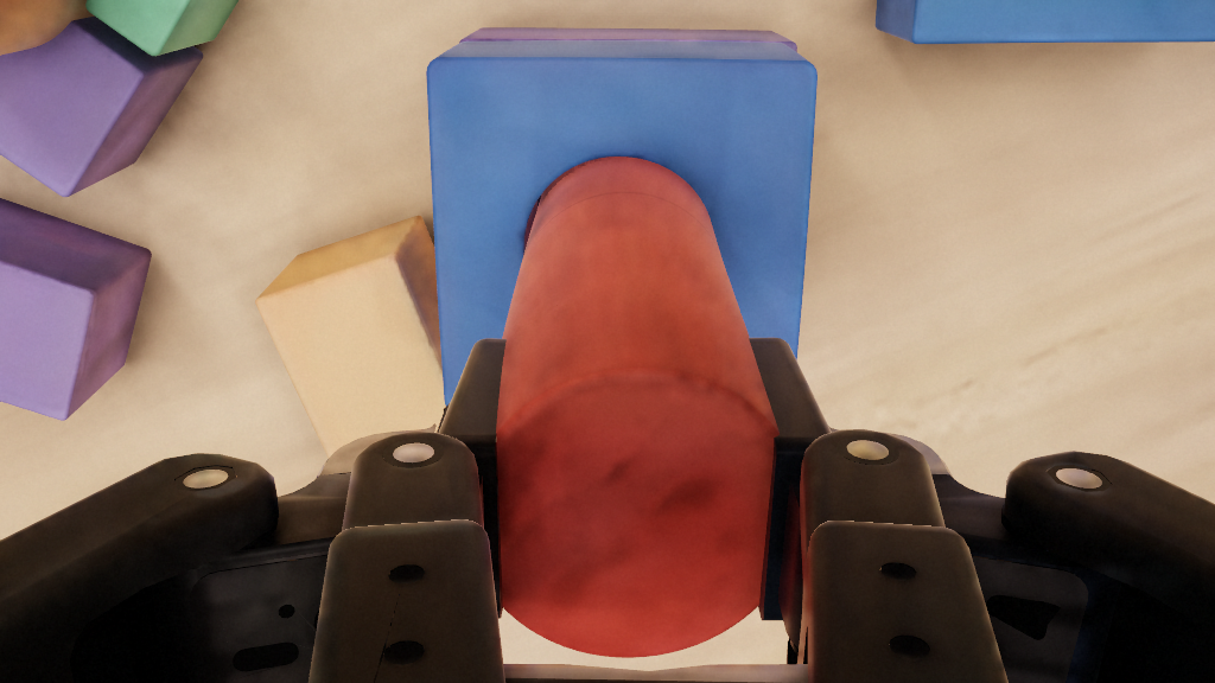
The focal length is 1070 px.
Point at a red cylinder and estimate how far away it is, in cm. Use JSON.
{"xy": [655, 550], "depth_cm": 11.9}
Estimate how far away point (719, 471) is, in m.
0.115
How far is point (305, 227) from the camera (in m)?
0.293
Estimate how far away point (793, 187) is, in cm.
21.1
